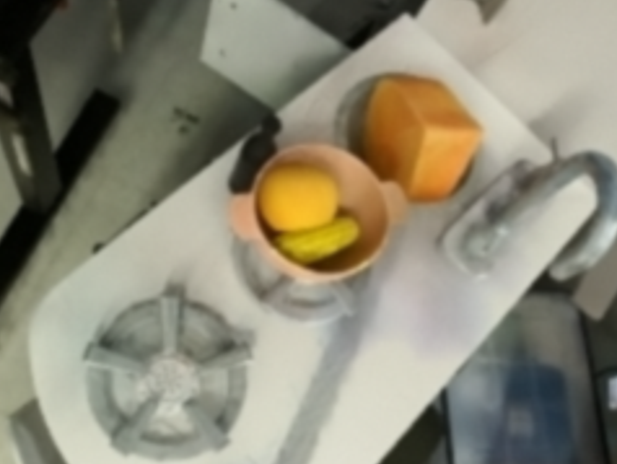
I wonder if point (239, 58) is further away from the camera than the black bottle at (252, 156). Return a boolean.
true

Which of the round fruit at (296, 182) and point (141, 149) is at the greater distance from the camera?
point (141, 149)

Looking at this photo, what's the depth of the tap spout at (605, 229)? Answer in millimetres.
about 522 mm

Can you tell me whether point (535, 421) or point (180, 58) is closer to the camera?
point (535, 421)

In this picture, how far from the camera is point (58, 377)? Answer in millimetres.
about 494 mm

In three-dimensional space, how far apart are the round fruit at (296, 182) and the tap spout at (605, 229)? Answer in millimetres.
about 240 mm

